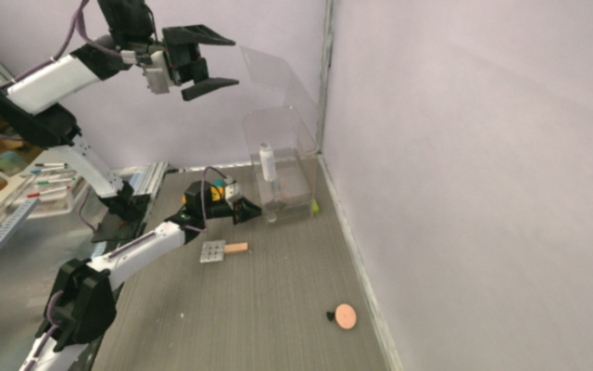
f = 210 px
Camera distance of the surface at (107, 282) in cm? No need to be exact. Answer: approx. 38 cm
Let me know whether the surface at (411, 297) is farther from the camera than 20 cm. True or false? Answer: true
Please tell me the depth of the surface at (11, 268) as seen from the camera. (Unit: cm) No need to be exact. Answer: approx. 66 cm
Looking at this photo, what's the depth of the clear plastic organizer located at (296, 190) in cm? No need to be exact. Answer: approx. 62 cm
How far back from the lens is the surface at (198, 212) in cm? No need to be exact. Answer: approx. 59 cm
I want the one farther from the camera, the surface at (141, 366) or the surface at (485, 185). Answer: the surface at (141, 366)
